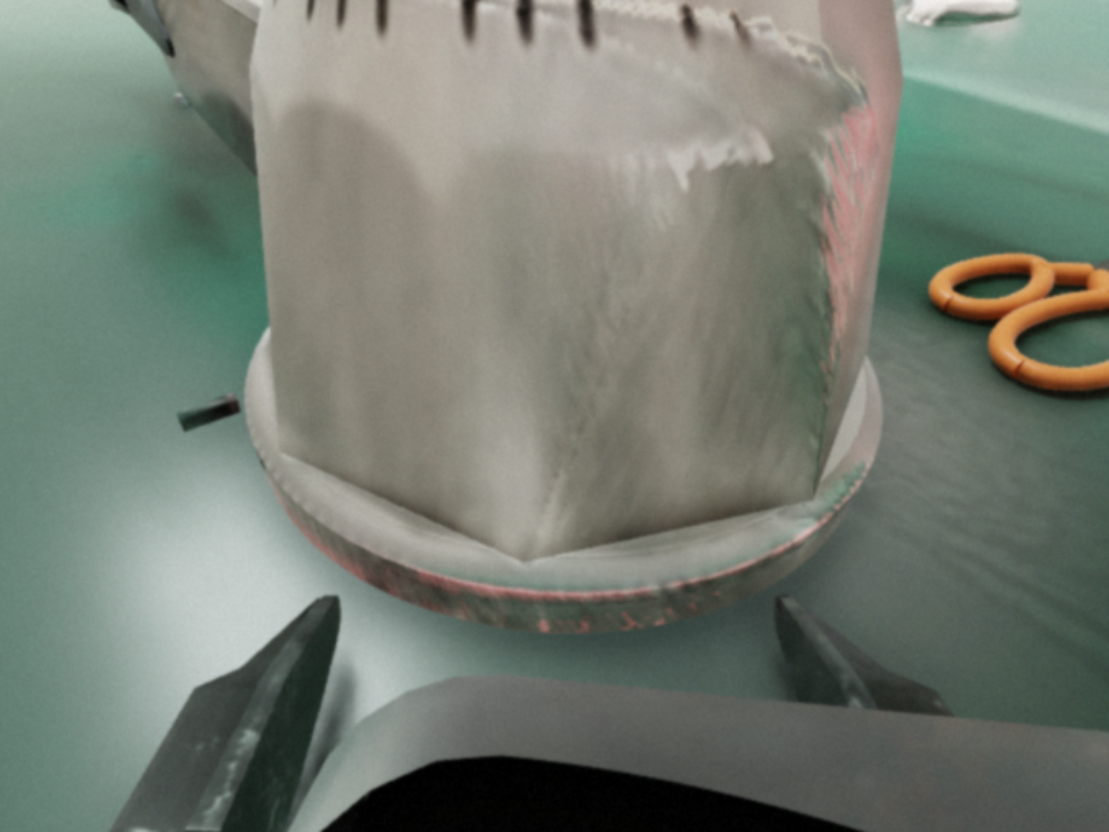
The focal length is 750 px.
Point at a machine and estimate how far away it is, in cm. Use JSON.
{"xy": [543, 214], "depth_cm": 11.2}
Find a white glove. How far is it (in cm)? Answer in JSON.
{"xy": [917, 2], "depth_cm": 63.8}
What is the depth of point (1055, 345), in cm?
24.9
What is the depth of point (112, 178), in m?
0.357
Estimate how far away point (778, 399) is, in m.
0.137
